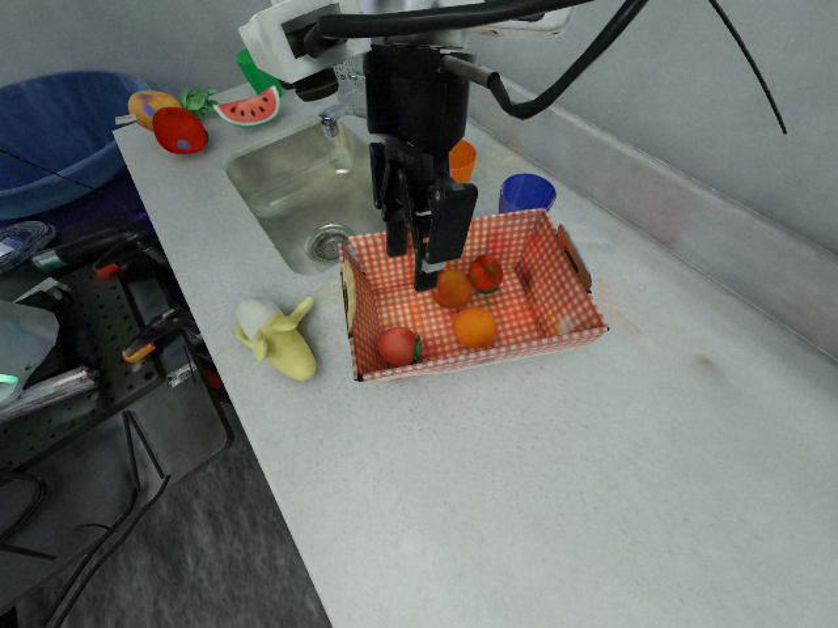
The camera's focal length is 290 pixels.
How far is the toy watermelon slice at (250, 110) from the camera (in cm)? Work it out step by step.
Actual span ≈ 11.9 cm
Edge pixels: (224, 120), (279, 101)
Span in pixels = √((279 − 224)² + (120 − 101)²) = 58 px
Distance = focal length × actual span / span in pixels = 290 × 11.9 / 58 = 59.5 cm
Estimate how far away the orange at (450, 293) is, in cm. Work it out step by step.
Actual span ≈ 5.3 cm
Edge pixels: (443, 307), (462, 272)
Span in pixels = √((462 − 443)² + (307 − 272)²) = 40 px
Distance = focal length × actual span / span in pixels = 290 × 5.3 / 40 = 38.4 cm
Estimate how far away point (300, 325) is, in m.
0.41
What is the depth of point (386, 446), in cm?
33.7
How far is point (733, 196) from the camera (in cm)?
37.2
